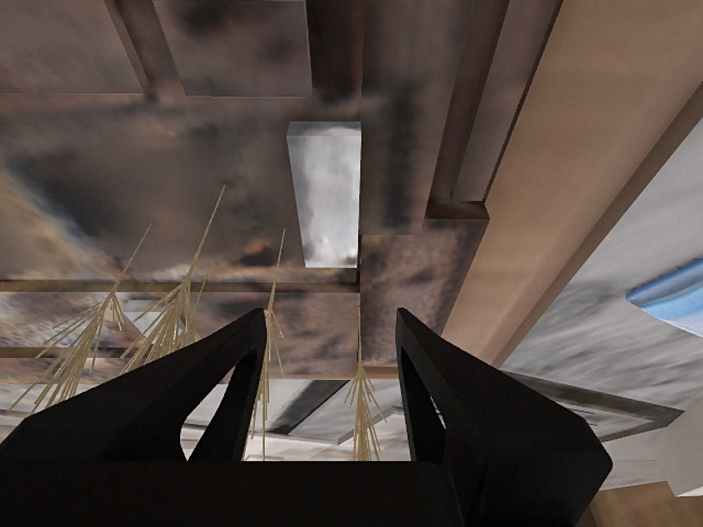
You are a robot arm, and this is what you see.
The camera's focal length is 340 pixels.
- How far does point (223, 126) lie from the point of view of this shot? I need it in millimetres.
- 140 millimetres
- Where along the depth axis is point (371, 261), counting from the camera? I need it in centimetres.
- 20.6 centimetres
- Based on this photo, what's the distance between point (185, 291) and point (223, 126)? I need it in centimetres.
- 7.0 centimetres
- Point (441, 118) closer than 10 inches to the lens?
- yes
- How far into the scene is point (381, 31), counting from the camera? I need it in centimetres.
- 11.4 centimetres
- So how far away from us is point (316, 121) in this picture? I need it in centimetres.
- 13.9 centimetres
